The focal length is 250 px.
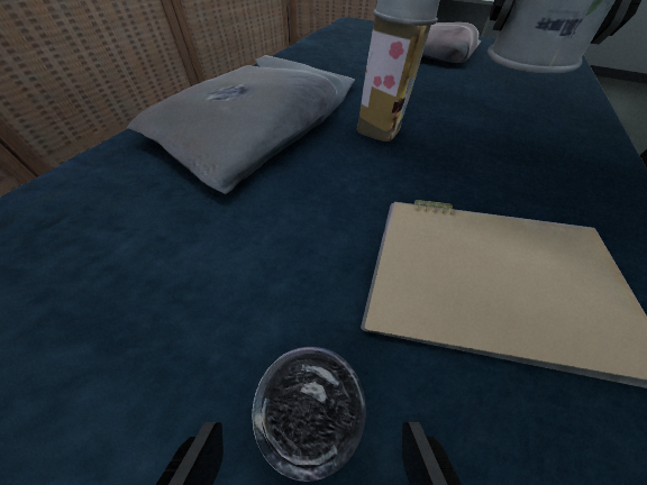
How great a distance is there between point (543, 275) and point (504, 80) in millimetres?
522

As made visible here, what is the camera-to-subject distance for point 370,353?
0.19 meters

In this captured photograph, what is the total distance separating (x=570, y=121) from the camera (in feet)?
1.40

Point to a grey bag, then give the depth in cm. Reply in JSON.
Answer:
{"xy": [237, 144], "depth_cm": 29.7}

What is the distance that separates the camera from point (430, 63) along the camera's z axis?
1.936ft

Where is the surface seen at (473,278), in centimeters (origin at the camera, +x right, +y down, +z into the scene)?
(13.1, 3.2, 22.1)

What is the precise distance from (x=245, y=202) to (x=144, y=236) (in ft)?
0.34

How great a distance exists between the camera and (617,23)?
17.2cm

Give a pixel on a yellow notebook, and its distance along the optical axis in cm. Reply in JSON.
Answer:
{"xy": [568, 282], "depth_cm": 22.0}

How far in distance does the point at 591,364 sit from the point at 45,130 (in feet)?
3.11

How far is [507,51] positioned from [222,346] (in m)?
0.32

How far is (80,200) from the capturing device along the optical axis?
0.925 feet

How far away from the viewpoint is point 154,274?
0.23 metres

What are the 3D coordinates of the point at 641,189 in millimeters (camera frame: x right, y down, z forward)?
(402, -67, 316)

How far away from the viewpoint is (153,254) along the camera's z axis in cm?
23.9

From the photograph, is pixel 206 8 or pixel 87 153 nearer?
pixel 87 153

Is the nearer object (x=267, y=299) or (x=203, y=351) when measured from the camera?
(x=203, y=351)

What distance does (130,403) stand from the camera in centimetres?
16.6

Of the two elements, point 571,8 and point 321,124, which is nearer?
point 571,8
